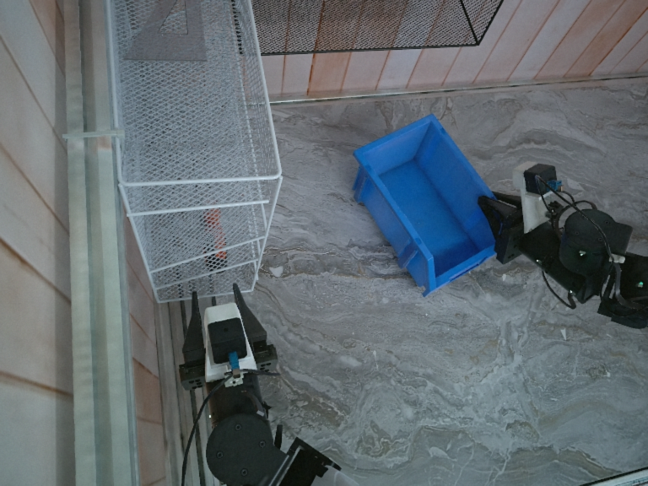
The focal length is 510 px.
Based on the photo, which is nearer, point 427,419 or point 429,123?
point 427,419

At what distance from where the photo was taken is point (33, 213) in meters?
0.308

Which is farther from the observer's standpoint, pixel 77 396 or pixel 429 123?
pixel 429 123

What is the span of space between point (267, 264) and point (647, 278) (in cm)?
51.7

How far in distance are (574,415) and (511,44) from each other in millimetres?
665

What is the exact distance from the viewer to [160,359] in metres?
0.775

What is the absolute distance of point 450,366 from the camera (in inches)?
31.41

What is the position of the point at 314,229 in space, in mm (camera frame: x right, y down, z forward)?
(-16, -22, 844)

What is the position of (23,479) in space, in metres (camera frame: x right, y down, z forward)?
(-0.146, 0.115, 0.248)

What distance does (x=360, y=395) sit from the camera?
0.760m

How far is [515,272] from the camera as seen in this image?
87.7 cm

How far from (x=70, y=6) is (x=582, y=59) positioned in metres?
0.996

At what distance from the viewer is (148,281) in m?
0.788

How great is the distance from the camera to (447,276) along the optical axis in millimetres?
782

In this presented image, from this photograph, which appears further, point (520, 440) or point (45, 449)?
point (520, 440)

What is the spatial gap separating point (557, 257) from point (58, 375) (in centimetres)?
59.4

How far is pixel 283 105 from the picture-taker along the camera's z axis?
92.4 centimetres

